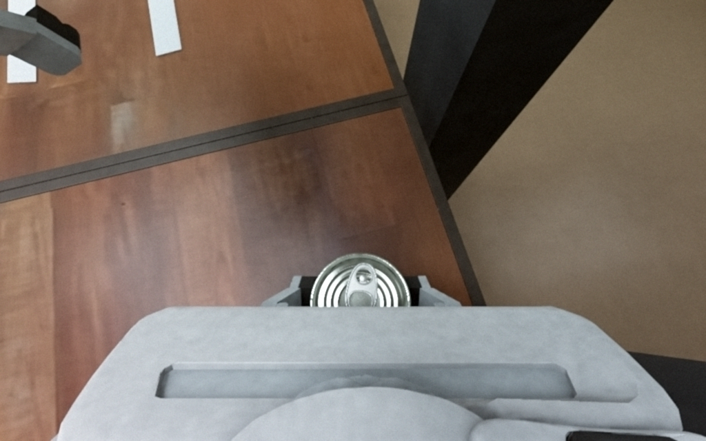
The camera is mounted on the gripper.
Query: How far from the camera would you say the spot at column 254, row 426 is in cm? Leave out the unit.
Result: 7.9
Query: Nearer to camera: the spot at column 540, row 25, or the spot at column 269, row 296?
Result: spot at column 269, row 296
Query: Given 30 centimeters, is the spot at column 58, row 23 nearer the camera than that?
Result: yes
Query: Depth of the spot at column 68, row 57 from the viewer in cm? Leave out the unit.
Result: 14.0
